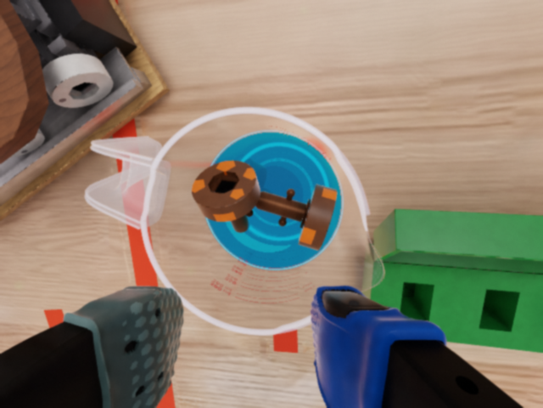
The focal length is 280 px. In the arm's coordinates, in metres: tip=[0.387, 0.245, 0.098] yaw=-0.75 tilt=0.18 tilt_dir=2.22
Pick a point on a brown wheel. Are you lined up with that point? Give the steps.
Brown wheel: pixel (236, 195)
Where the gripper would land: (284, 225)
Gap right in the picture ≈ -0.019 m
Gap up in the picture ≈ 0.022 m
Picture right, in the arm's axes = (cos(yaw), sin(yaw)) = (cos(-0.75), sin(-0.75)) = (0.732, -0.682)
Picture up, in the arm's axes = (-sin(yaw), cos(yaw)) = (0.682, 0.732)
Move = gap right * picture right + gap up * picture up = -0.019 * (0.732, -0.682) + 0.022 * (0.682, 0.732) = (0.001, 0.029) m
New position = tip + move = (0.387, 0.245) + (0.001, 0.029) = (0.388, 0.274) m
Length of the move = sqrt(0.001^2 + 0.029^2) = 0.029 m
Lined up (within 0.02 m)? 0.029 >= 0.02, so no
